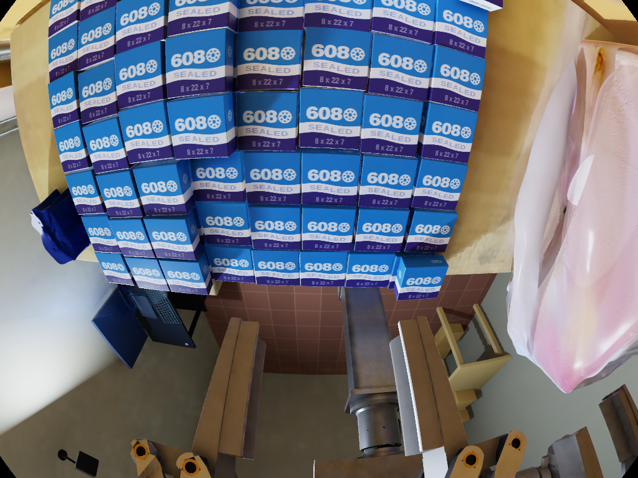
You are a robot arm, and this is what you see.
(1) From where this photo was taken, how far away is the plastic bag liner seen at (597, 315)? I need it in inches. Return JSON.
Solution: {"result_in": 4.2}
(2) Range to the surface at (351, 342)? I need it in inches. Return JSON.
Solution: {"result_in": 27.3}
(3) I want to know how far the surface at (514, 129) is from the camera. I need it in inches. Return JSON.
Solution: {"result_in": 5.9}
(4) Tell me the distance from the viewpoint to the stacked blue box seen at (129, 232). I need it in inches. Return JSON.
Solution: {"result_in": 6.4}
